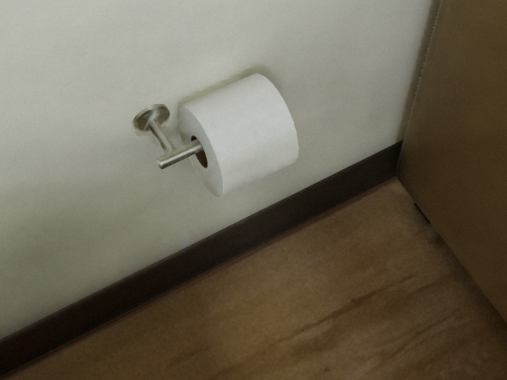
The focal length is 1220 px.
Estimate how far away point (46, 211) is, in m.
1.515
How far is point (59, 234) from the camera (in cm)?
157.7
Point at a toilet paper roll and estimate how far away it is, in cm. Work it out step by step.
Pixel: (257, 130)
Opposite edges: (219, 89), (258, 179)
Size in the image = √((258 - 219)² + (179 - 89)²) = 98 px
Real size ≈ 11.6 cm
Distance from the camera = focal length × real size / size in the image = 1220 × 11.6 / 98 = 144.4 cm
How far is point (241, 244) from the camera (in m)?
1.892
